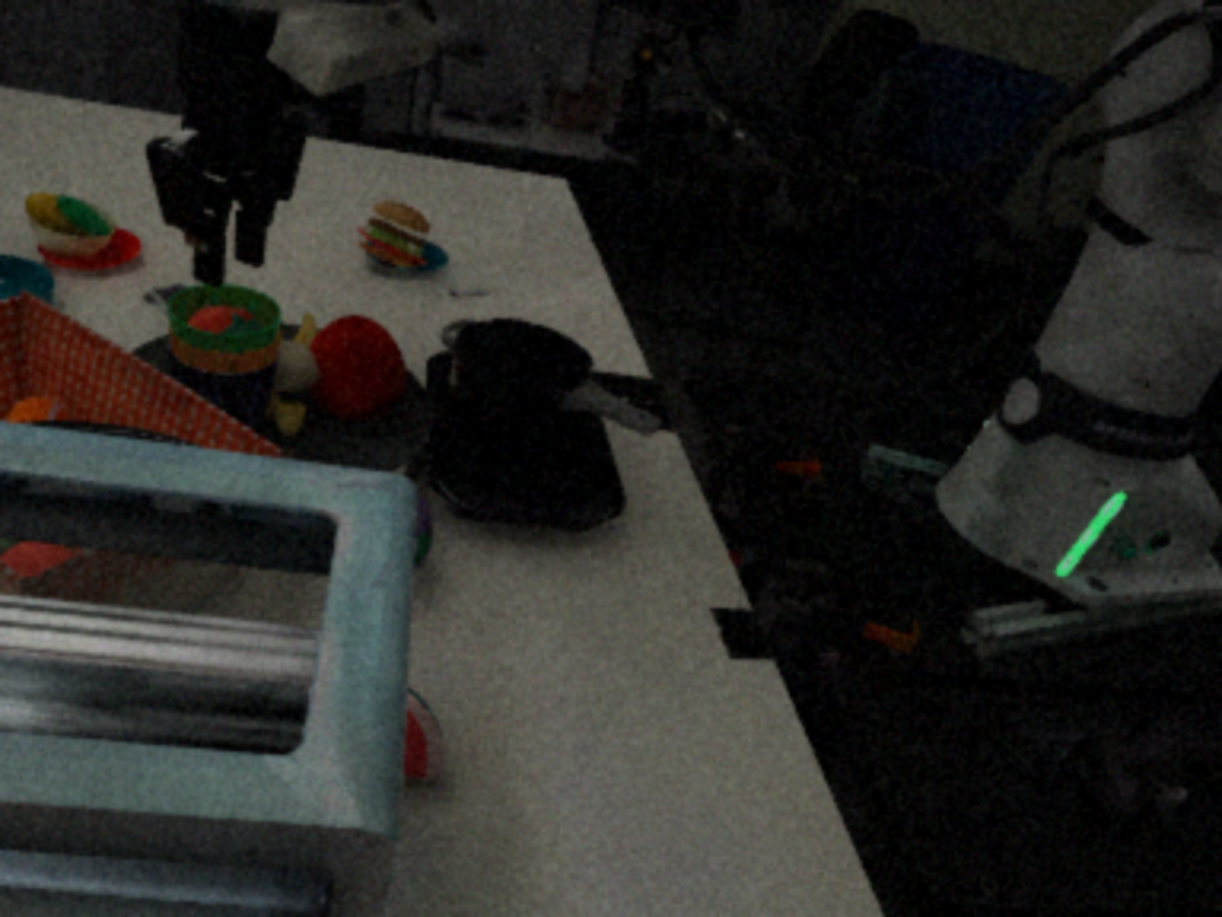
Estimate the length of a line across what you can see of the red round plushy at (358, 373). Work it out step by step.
Physical size ≈ 8.4 cm
Edge pixels: (358, 316), (358, 419)
Size in pixels = 419 - 316 = 103 px
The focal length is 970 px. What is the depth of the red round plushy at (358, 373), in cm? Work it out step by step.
Depth = focal length × physical size / size in pixels = 970 × 8.4 / 103 = 79.1 cm
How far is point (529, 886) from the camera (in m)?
0.501
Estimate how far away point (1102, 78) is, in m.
0.523
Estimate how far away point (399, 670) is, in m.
0.335
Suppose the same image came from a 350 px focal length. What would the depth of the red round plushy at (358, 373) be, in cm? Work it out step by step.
Depth = focal length × physical size / size in pixels = 350 × 8.4 / 103 = 28.5 cm
